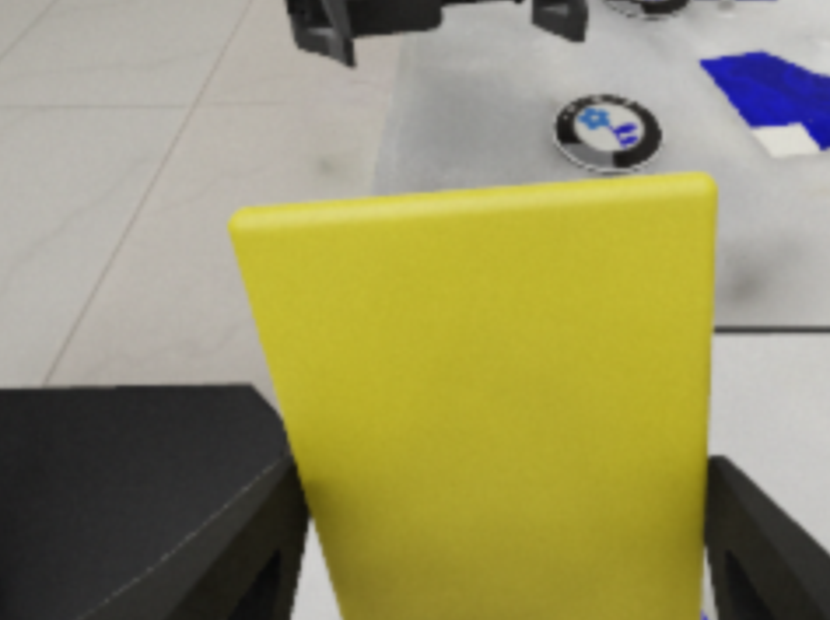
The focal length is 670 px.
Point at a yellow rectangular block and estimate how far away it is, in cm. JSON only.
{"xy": [509, 348], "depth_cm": 10.2}
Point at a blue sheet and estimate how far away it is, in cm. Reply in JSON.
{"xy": [768, 113], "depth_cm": 46.0}
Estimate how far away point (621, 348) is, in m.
0.10
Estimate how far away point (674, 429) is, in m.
0.11
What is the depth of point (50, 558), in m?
0.71
